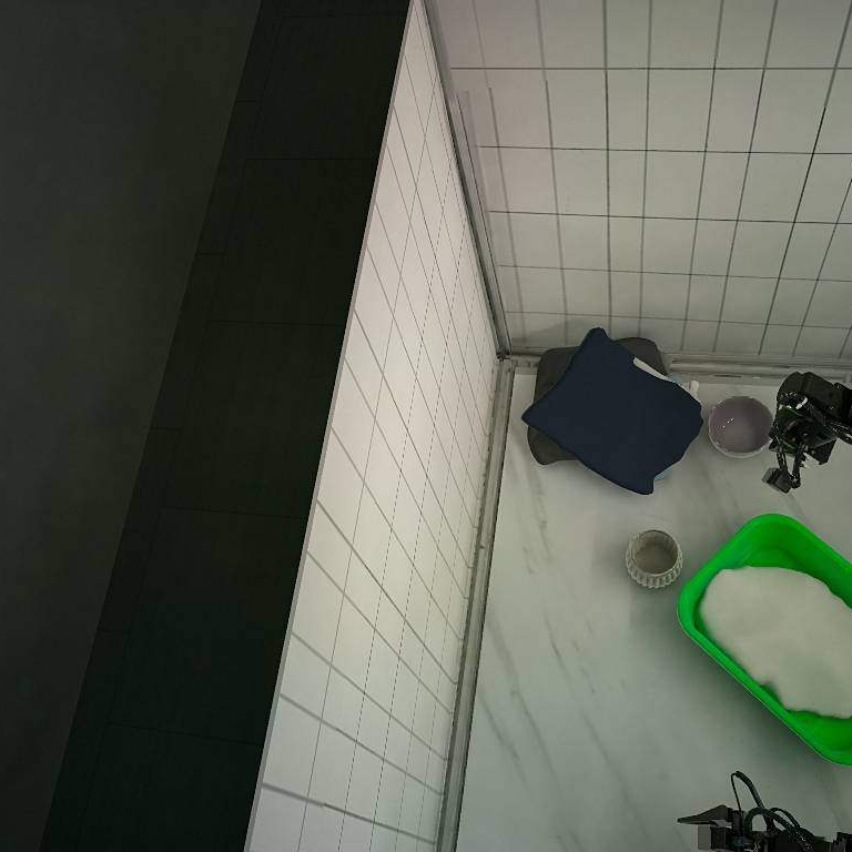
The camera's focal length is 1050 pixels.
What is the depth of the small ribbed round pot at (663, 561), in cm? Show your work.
Physical span ≈ 9.8 cm
Opposite edges: (653, 529), (653, 586)
Span in pixels = 586 - 529 = 57 px
Distance = focal length × physical span / span in pixels = 1050 × 9.8 / 57 = 180.5 cm
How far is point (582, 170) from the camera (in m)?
1.579
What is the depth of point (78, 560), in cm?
275.3
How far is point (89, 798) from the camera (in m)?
2.682
